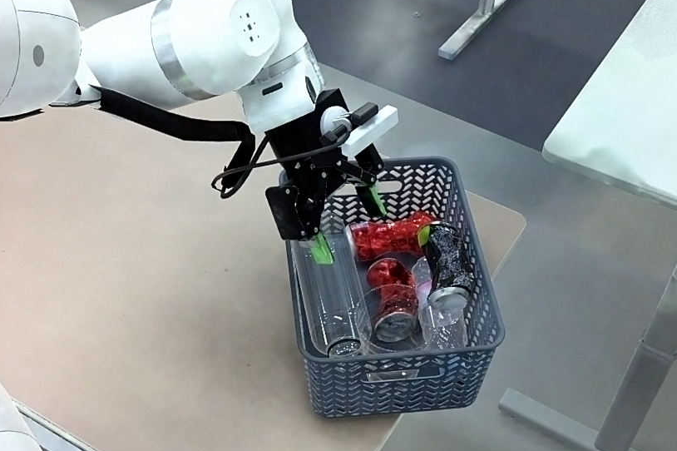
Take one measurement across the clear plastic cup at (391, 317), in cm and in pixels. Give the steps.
Physical size ≈ 9.5 cm
Edges: (355, 321), (439, 314)
Apparent size = √((439 - 355)² + (321 - 314)²) = 84 px
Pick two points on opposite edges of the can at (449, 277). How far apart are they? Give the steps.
Physical size ≈ 11.4 cm
Edges: (439, 221), (456, 311)
Apparent size = √((456 - 439)² + (311 - 221)²) = 92 px
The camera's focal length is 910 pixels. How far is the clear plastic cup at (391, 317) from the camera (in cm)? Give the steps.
Depth = focal length × physical size / apparent size = 910 × 9.5 / 84 = 102.9 cm
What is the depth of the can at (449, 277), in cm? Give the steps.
Depth = focal length × physical size / apparent size = 910 × 11.4 / 92 = 112.8 cm
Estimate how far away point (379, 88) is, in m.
2.824
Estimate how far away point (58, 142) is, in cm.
134.7
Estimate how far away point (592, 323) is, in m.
2.258
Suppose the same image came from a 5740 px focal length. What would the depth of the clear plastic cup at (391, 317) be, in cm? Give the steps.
Depth = focal length × physical size / apparent size = 5740 × 9.5 / 84 = 649.2 cm
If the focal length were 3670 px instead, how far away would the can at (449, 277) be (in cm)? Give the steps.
Depth = focal length × physical size / apparent size = 3670 × 11.4 / 92 = 454.8 cm
